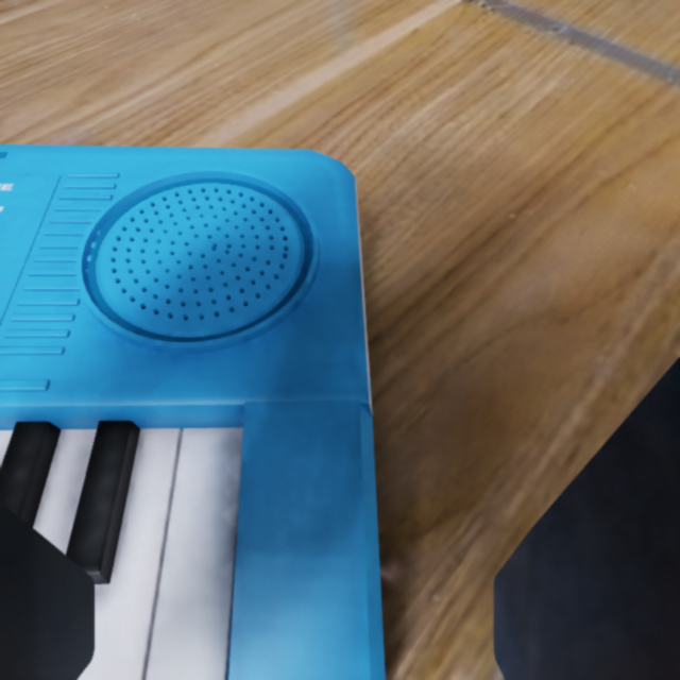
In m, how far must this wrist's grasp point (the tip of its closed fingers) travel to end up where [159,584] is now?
0.049

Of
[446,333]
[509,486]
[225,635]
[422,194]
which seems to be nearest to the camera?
[225,635]

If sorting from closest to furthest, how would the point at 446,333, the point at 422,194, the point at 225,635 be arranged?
the point at 225,635
the point at 446,333
the point at 422,194

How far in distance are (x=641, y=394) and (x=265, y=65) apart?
0.816ft

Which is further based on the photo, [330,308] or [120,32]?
[120,32]

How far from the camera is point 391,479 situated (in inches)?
6.02

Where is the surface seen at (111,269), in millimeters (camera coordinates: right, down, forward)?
(-63, -19, 135)

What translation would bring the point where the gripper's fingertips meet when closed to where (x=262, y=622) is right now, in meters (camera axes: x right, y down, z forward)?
(-0.009, 0.017, 0.028)

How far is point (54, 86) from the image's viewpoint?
0.838ft

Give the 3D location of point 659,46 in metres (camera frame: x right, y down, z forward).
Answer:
(0.197, -0.181, 0.302)

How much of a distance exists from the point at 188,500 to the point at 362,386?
0.049 m

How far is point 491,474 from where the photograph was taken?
15.5 centimetres

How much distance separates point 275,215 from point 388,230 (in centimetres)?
7.4

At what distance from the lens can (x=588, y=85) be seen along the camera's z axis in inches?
10.85

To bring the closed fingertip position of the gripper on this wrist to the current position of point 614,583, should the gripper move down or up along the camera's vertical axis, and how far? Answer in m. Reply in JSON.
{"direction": "up", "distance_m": 0.019}

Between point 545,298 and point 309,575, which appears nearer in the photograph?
point 309,575

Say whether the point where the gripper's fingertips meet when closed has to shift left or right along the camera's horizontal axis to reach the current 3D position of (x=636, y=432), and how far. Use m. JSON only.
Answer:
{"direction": "right", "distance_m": 0.030}

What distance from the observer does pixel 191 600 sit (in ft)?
0.344

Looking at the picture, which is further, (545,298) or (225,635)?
(545,298)

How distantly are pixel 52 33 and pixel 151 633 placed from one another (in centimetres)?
32.4

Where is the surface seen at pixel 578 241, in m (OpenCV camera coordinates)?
(0.103, -0.042, 0.211)

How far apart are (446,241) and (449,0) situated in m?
0.217

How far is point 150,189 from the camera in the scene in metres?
0.153

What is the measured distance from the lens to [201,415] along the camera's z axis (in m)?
0.120

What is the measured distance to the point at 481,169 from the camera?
23.4cm

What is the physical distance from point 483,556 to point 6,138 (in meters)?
0.270

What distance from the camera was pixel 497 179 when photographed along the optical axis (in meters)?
0.230
